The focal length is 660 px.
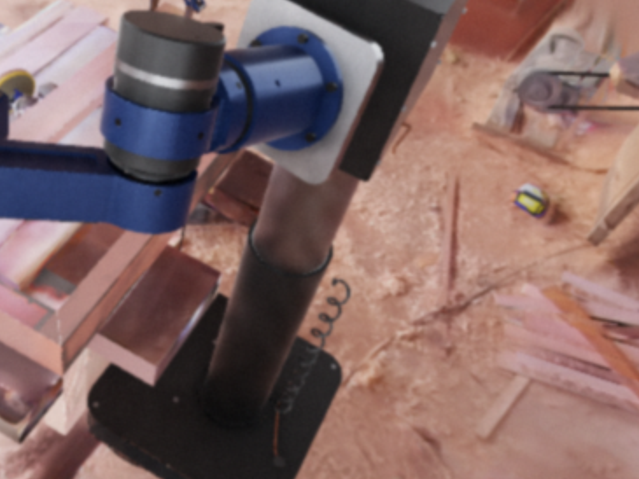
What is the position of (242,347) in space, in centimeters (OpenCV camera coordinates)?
(-15.9, 22.0, 133.7)

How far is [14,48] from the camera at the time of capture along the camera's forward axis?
136.1cm

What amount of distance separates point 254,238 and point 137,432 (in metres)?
0.64

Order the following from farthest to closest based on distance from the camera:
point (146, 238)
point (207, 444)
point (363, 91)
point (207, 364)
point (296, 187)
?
point (207, 364) > point (207, 444) > point (146, 238) > point (296, 187) > point (363, 91)

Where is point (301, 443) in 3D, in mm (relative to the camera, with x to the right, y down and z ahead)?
(-45, 492, 1596)

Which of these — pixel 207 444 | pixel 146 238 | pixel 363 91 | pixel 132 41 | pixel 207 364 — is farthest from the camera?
pixel 207 364

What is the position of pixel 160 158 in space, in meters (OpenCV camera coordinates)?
(-0.125, -0.064, 0.505)

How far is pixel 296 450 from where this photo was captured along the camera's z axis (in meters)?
1.58

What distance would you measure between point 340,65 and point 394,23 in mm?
87

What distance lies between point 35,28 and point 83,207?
108.1 centimetres

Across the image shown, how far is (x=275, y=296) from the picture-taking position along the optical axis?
1.19m

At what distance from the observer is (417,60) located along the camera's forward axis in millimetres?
720

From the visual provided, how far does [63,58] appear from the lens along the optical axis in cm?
135.8

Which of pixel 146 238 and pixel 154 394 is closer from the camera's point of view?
pixel 146 238

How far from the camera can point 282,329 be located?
1280mm

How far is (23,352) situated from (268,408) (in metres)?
0.73

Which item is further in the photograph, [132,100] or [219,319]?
[219,319]

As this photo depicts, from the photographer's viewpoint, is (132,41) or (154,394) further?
(154,394)

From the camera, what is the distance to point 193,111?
0.51 metres

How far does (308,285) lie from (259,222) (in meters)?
0.15

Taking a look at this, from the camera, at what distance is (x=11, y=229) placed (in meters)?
1.05

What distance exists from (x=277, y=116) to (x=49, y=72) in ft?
3.00

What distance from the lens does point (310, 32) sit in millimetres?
665
